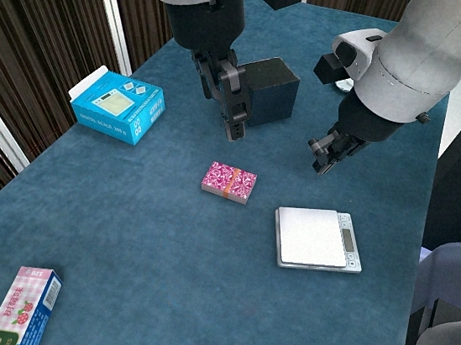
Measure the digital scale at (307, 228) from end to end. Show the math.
True span ≈ 12.7 cm
Edges: (275, 237), (355, 242)
Span in the image = √((355 − 275)² + (242 − 237)²) = 80 px
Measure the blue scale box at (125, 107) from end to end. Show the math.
True span ≈ 18.6 cm
Edges: (73, 86), (155, 119)
Span in the image = √((155 − 73)² + (119 − 86)²) = 88 px
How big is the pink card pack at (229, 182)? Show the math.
True span ≈ 8.9 cm
Edges: (206, 174), (251, 190)
Span in the image = √((251 − 206)² + (190 − 174)²) = 48 px
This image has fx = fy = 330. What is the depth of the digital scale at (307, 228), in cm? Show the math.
Distance from the camera = focal length × true span ÷ span in the image = 330 × 12.7 ÷ 80 = 52.4 cm
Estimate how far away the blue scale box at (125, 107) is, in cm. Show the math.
Distance from the camera = focal length × true span ÷ span in the image = 330 × 18.6 ÷ 88 = 69.8 cm
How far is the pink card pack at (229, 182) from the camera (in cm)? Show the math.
Distance from the camera = focal length × true span ÷ span in the image = 330 × 8.9 ÷ 48 = 61.2 cm
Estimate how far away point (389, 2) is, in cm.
151.5
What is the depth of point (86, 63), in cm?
111.2
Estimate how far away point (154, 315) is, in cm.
48.8
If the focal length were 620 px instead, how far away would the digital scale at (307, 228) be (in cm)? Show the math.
Distance from the camera = focal length × true span ÷ span in the image = 620 × 12.7 ÷ 80 = 98.4 cm
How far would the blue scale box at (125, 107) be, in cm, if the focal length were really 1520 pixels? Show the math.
Distance from the camera = focal length × true span ÷ span in the image = 1520 × 18.6 ÷ 88 = 321.3 cm
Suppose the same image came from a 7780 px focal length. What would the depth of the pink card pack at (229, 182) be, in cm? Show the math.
Distance from the camera = focal length × true span ÷ span in the image = 7780 × 8.9 ÷ 48 = 1442.5 cm
